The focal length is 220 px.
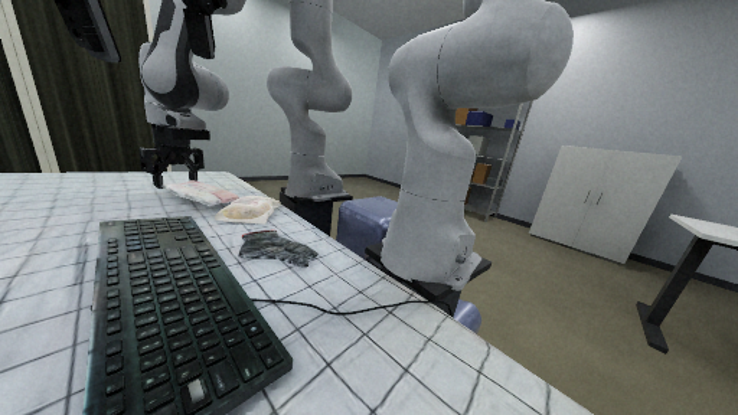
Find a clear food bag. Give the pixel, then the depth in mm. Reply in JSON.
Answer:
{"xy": [255, 206], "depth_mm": 527}

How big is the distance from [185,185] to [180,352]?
54.5cm

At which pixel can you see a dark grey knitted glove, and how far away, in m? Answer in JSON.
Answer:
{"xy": [260, 250], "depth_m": 0.395}

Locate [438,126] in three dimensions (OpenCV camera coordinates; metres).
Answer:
(0.107, -0.125, 0.340)

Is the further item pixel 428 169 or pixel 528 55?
pixel 428 169

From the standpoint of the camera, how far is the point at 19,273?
0.286 m

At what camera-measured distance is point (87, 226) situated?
0.410 metres

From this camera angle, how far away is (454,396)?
21.1cm

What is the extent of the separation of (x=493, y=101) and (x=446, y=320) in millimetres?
298

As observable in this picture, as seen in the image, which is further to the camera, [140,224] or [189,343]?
[140,224]

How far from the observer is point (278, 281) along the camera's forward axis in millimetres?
335

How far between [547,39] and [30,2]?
1.691 m

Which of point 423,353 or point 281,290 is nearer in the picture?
point 423,353

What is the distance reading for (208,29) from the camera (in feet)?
0.722

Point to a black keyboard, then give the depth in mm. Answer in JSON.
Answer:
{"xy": [209, 359], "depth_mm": 196}

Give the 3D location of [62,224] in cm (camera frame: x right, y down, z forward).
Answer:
(-56.5, 3.1, 40.8)

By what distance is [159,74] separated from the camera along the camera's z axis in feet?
1.404

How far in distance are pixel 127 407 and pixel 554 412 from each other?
354mm

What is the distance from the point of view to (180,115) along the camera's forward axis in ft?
1.766

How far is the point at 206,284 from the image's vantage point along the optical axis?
0.948 ft
